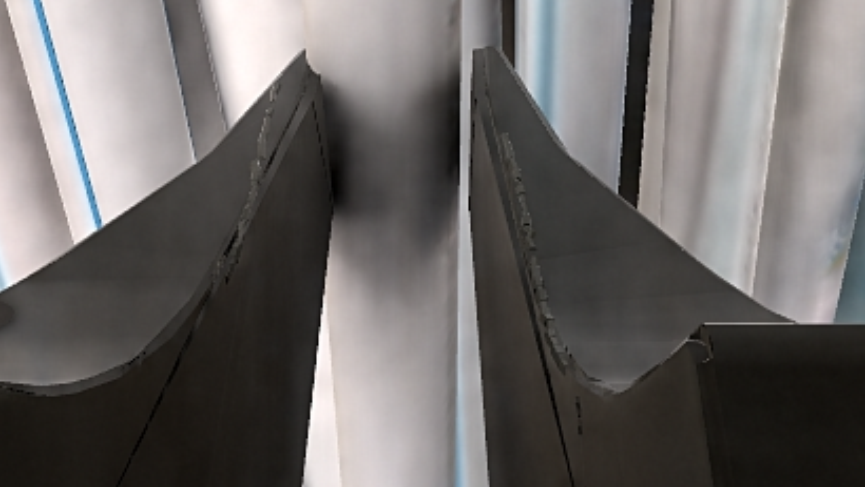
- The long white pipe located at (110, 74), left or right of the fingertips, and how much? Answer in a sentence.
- The lateral move that lines the hand up with the long white pipe located at (110, 74) is 4.3 centimetres to the left.
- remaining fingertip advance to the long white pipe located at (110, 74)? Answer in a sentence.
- Only counting the approach direction, the long white pipe located at (110, 74) is forward of the fingertip plane by 1.8 centimetres.
